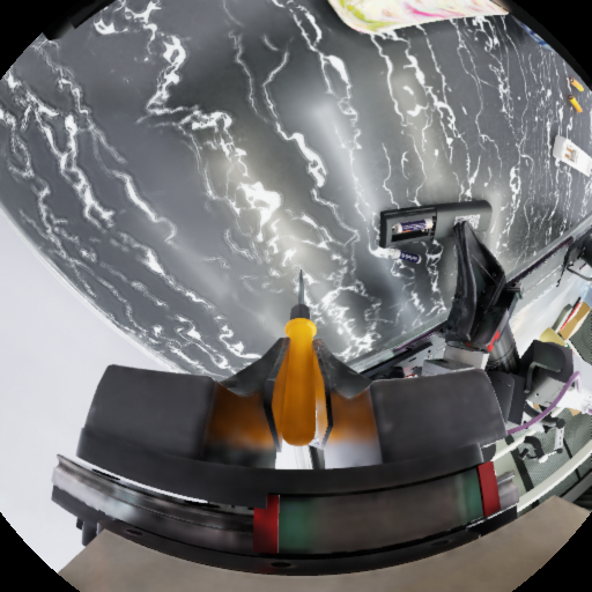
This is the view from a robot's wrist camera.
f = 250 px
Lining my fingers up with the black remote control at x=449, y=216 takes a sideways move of 16.0 cm right.
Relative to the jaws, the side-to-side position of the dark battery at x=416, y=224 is 11.6 cm right.
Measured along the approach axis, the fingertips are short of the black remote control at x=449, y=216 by 13.6 cm.
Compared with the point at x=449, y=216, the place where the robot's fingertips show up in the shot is lower.
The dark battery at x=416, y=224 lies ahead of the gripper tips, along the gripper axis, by 12.5 cm.
